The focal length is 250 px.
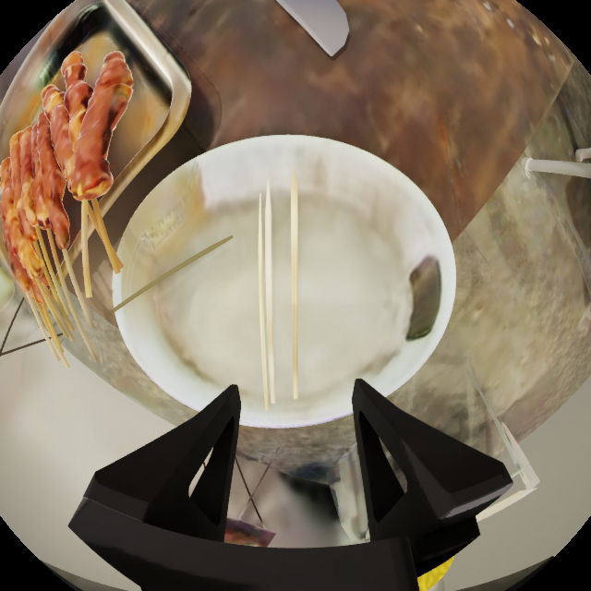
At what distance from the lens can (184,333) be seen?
222 mm

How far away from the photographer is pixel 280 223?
173mm

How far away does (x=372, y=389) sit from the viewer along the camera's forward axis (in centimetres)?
9.2

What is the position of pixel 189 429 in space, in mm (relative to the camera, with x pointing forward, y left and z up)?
(65, 32, -41)

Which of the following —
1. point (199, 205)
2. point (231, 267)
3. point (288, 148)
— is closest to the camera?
point (288, 148)

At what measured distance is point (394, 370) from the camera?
0.749ft

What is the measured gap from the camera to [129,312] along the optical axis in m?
0.198

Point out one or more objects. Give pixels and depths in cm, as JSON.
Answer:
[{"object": "meat skewer", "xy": [110, 80], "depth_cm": 10.1}]

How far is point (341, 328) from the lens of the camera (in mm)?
217

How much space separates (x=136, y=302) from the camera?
0.197 meters

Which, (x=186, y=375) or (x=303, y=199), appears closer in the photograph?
(x=303, y=199)

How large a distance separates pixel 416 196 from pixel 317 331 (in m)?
0.136

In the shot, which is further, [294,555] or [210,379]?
[210,379]

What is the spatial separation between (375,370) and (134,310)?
0.239m

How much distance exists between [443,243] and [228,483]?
19.9 cm

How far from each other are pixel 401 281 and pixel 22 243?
1.164 feet

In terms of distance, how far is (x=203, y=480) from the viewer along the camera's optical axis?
0.077 meters

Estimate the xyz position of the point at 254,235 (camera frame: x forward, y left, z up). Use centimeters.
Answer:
(17.8, 3.0, 4.3)
